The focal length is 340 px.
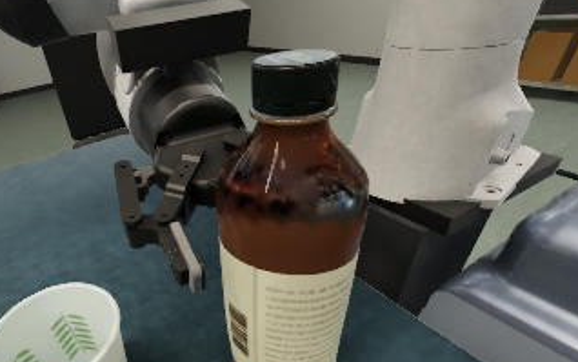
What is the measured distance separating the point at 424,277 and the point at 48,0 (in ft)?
1.53

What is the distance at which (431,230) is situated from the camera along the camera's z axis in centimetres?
39.4

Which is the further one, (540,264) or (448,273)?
(448,273)

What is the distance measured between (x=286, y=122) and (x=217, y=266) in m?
0.22

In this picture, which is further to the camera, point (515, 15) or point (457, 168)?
point (457, 168)

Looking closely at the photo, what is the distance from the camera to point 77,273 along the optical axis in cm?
28.6

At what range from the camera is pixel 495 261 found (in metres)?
0.41

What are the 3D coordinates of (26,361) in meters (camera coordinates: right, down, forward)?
(-0.154, 0.105, 0.147)

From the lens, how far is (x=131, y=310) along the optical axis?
25.3cm

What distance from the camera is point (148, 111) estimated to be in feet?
0.80

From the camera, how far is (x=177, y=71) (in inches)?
10.05

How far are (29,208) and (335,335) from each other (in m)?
0.44

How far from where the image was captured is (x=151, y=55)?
221mm

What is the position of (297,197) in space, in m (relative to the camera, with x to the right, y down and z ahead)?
(0.000, 0.008, 0.130)

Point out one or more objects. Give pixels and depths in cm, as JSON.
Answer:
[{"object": "brown drink bottle", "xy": [293, 324], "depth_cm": 15.7}]

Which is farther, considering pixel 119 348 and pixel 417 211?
pixel 417 211

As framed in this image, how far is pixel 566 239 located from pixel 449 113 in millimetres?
141

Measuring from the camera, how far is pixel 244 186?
135mm
